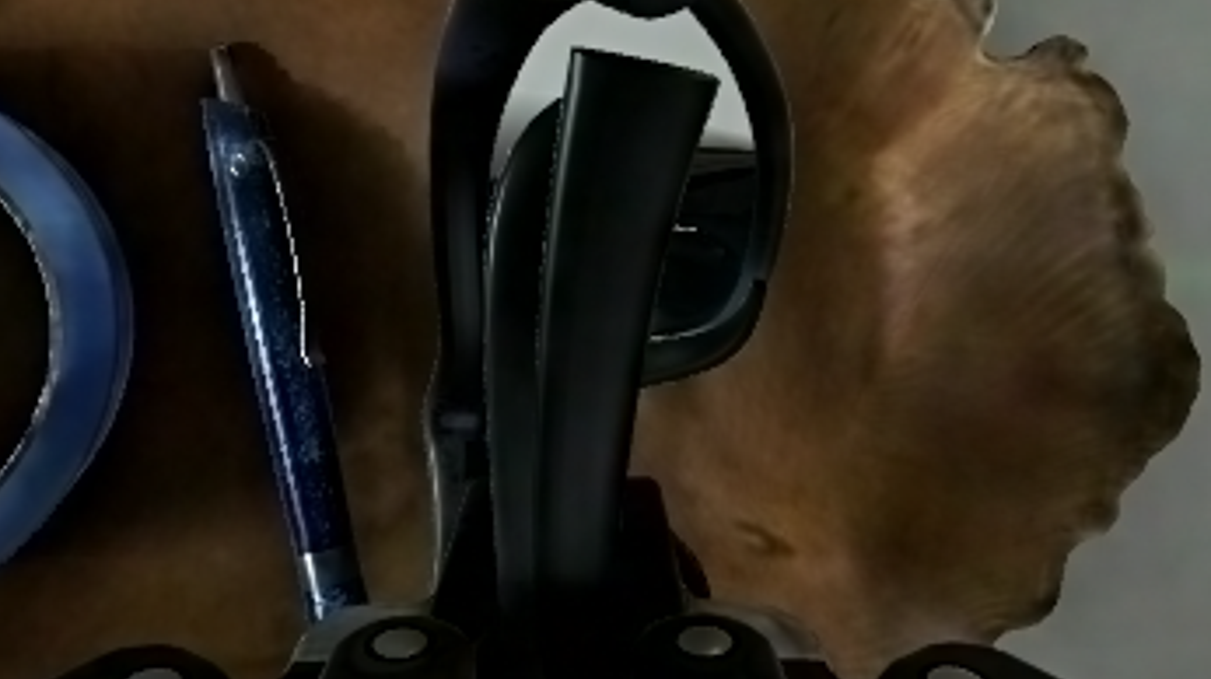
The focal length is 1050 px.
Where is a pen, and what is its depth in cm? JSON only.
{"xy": [288, 320], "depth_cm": 18.3}
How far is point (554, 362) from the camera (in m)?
0.086
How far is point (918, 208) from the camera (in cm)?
19.1
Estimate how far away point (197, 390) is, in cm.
20.3
